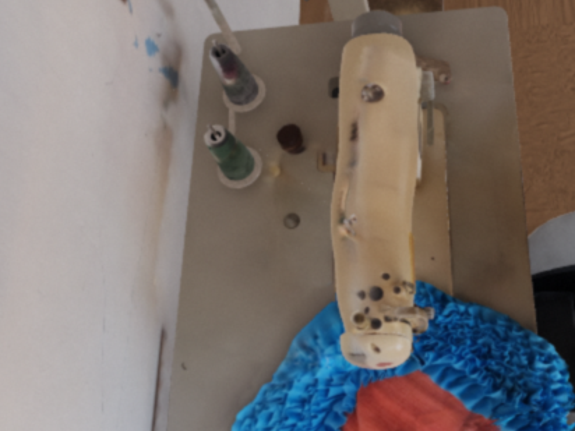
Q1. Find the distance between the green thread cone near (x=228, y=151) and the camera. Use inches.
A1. 42.9 inches

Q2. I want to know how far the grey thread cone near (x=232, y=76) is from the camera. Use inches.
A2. 45.0 inches

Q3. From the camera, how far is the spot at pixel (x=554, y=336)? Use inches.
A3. 58.8 inches

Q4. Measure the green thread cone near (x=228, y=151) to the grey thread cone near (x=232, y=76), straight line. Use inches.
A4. 5.4 inches

